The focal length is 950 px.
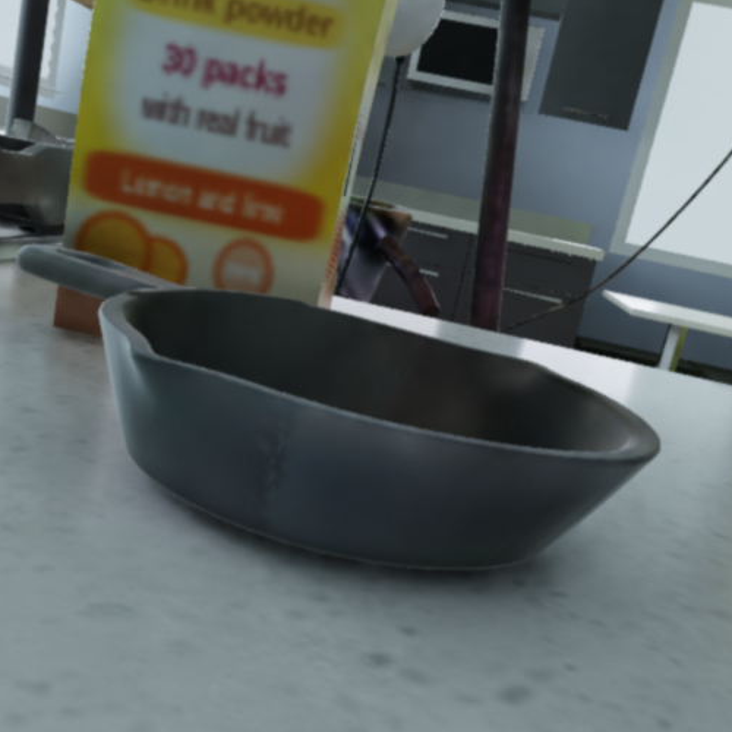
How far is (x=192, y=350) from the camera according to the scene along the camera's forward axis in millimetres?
187

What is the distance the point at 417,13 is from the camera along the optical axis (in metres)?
0.860

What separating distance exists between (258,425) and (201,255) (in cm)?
12.6

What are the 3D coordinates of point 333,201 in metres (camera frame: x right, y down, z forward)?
(-0.008, -0.041, 0.240)

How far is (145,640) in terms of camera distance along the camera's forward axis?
101mm

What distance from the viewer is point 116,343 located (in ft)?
0.466

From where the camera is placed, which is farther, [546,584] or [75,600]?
[546,584]

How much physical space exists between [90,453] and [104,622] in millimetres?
59

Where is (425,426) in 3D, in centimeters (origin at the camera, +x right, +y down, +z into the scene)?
(1.2, 1.3, 20.0)

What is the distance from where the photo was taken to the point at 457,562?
0.137m

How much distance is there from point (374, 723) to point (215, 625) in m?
0.023

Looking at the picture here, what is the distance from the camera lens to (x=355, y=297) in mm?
1105

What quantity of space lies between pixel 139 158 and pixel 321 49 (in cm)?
5.2

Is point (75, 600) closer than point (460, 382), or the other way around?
point (75, 600)

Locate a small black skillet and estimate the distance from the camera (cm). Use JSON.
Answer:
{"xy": [434, 416], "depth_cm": 20.0}

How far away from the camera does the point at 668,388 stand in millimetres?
391

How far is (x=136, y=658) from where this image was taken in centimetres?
9.7
